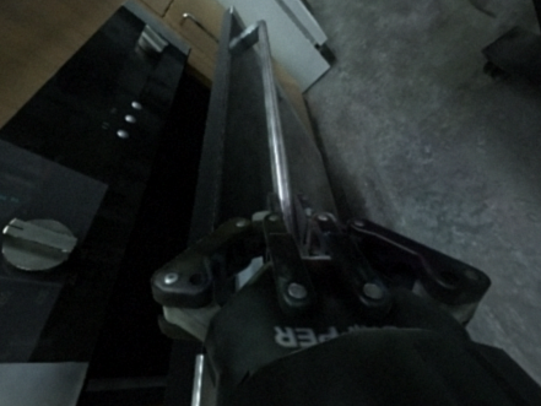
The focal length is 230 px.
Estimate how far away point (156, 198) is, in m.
0.872
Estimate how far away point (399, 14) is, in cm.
91.6
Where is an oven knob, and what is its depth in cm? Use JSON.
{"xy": [21, 249], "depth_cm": 15.6}
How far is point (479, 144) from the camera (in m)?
0.555
